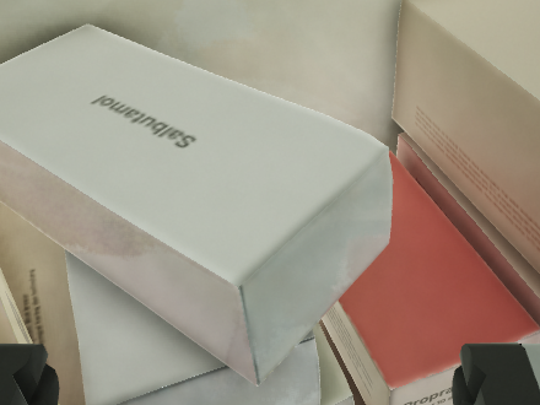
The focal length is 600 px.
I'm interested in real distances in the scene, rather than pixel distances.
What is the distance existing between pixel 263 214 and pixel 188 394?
4.9 centimetres

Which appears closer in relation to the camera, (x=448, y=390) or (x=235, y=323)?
(x=235, y=323)

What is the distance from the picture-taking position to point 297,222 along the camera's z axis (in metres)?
0.126

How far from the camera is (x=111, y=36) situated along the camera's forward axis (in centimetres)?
20.0

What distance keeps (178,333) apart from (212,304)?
29mm

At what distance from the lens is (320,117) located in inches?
6.08

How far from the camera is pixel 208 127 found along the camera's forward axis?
0.157 meters

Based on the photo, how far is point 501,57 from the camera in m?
0.199

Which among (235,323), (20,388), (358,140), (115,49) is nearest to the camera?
(20,388)

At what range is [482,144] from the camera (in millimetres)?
213

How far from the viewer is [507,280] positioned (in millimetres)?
214

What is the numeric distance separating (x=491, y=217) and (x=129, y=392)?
146 millimetres

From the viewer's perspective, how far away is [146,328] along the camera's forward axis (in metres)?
0.153

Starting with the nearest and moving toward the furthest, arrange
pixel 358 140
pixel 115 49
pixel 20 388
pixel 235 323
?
pixel 20 388 < pixel 235 323 < pixel 358 140 < pixel 115 49

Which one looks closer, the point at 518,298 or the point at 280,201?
the point at 280,201

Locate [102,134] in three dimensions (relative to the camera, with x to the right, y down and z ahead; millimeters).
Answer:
(-43, -18, 158)

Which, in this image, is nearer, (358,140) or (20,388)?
(20,388)

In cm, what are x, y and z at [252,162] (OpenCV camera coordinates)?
(-0.4, -0.9, 14.4)

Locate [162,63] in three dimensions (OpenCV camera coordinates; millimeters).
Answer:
(-32, -42, 184)

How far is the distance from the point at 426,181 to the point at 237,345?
152 millimetres

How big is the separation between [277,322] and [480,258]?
11.8cm

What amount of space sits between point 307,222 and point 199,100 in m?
0.059

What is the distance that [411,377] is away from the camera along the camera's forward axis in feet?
0.613
